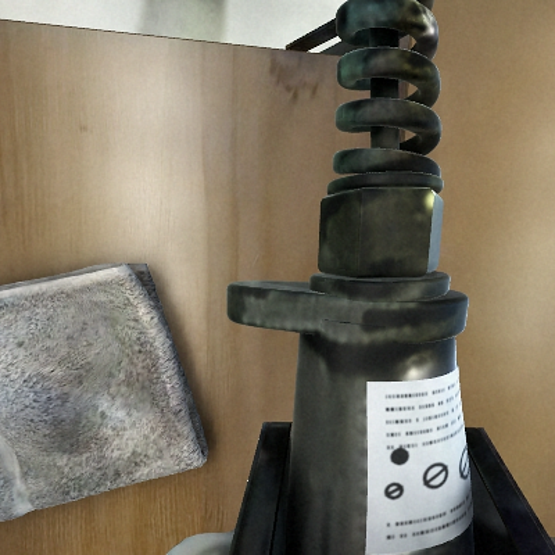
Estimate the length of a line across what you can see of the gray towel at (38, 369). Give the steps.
Physical span ~ 17.2 cm
Edges: (15, 283), (74, 500)
Apparent span = sqrt((74 - 15)**2 + (500 - 283)**2) = 225 px
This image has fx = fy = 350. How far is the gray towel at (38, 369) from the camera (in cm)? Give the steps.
Distance from the camera = focal length * physical span / apparent span = 350 * 17.2 / 225 = 26.8 cm
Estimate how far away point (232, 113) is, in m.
0.270
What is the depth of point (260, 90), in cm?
27.0
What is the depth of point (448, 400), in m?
0.070
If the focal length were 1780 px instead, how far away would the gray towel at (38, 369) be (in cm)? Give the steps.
Distance from the camera = focal length * physical span / apparent span = 1780 * 17.2 / 225 = 136.1 cm
